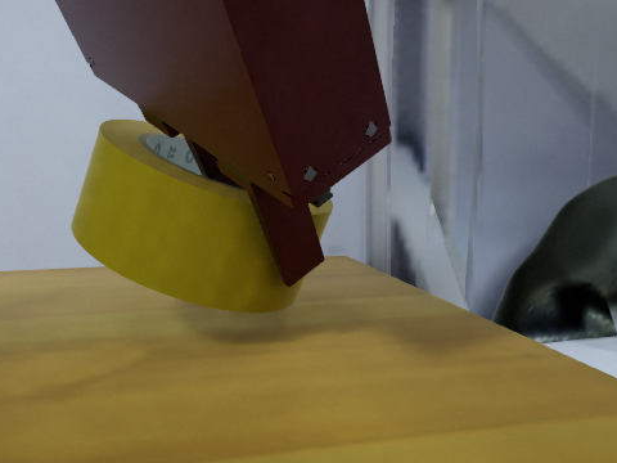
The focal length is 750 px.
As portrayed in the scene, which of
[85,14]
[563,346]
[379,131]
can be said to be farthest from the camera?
[563,346]

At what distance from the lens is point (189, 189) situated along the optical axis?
31.6cm

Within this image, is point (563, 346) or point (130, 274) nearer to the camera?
point (130, 274)

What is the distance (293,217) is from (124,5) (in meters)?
0.113

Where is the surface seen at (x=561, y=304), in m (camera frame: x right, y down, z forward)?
(0.188, 0.054, 0.566)

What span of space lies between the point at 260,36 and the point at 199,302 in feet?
0.518

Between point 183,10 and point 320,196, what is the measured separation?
7.3 centimetres

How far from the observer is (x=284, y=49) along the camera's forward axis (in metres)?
0.210

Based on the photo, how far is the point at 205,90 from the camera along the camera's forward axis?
0.242 metres

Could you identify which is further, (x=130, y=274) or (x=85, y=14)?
(x=130, y=274)

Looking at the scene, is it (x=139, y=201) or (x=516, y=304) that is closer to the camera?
(x=139, y=201)

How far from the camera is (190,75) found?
0.798ft

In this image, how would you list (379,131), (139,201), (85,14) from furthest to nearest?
1. (139,201)
2. (85,14)
3. (379,131)

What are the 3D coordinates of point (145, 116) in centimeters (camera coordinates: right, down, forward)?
(-7.2, -5.1, 33.0)

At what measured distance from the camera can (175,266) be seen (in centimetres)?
32.5

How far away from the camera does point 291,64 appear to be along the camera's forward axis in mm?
213

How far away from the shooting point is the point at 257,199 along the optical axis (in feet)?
0.992

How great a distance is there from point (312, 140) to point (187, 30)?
1.98 inches

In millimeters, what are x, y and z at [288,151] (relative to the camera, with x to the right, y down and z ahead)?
(-6, -24, 227)

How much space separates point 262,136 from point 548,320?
0.403 metres

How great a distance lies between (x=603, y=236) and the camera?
1.856ft

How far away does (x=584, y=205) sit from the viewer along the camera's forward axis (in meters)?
0.572

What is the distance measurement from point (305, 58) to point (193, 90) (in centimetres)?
5.1
